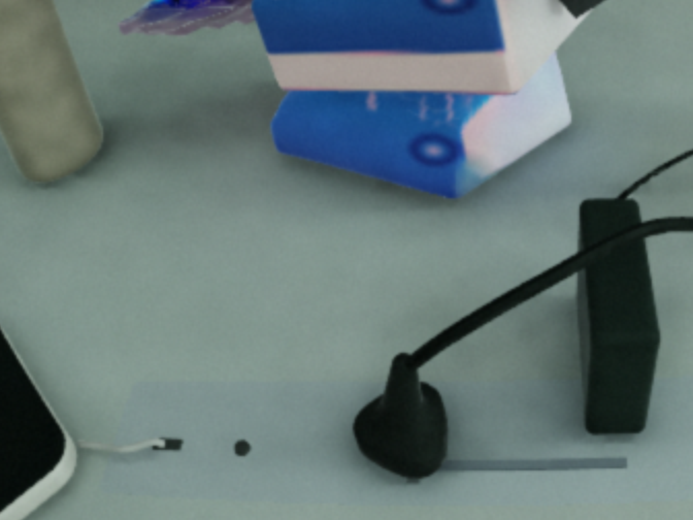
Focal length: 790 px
Q1. Can you tell me which is farther away, the cream water cup at (58, 112) or the power adapter at (607, 294)?
A1. The cream water cup

Q2. Which one's nearer, the black plug at (399, 417) or point (25, 153)?
A2. The black plug at (399, 417)

Q3. I want to know how far point (417, 518) is from the camera. Report lengths in m.
A3. 0.277 m

